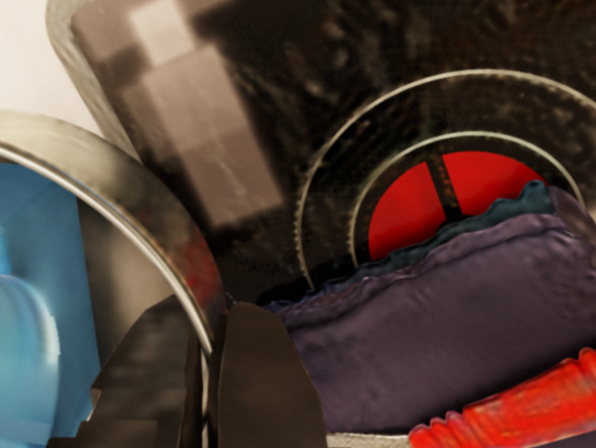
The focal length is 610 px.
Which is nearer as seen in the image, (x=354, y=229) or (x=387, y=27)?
(x=387, y=27)

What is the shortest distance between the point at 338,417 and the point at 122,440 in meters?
0.110

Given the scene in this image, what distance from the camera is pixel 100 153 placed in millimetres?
111

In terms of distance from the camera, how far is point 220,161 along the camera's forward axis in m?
0.170

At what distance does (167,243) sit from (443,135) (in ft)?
0.272

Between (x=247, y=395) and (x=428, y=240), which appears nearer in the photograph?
(x=247, y=395)

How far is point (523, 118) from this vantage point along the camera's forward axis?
156mm

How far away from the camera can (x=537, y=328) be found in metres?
0.163

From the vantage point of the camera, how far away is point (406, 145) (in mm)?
162

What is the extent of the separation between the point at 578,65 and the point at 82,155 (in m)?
0.114

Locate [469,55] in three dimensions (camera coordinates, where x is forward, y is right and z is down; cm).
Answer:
(15.1, 4.0, -4.0)

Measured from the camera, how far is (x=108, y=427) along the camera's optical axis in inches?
3.37

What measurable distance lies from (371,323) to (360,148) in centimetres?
4.7

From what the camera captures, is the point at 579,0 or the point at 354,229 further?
the point at 354,229

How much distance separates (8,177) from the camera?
11.8 cm

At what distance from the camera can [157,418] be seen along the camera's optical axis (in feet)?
0.288

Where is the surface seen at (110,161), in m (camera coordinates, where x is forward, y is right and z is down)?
(0.112, -0.035, -0.012)

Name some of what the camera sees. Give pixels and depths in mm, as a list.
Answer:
- red fork (593,385): 156 mm
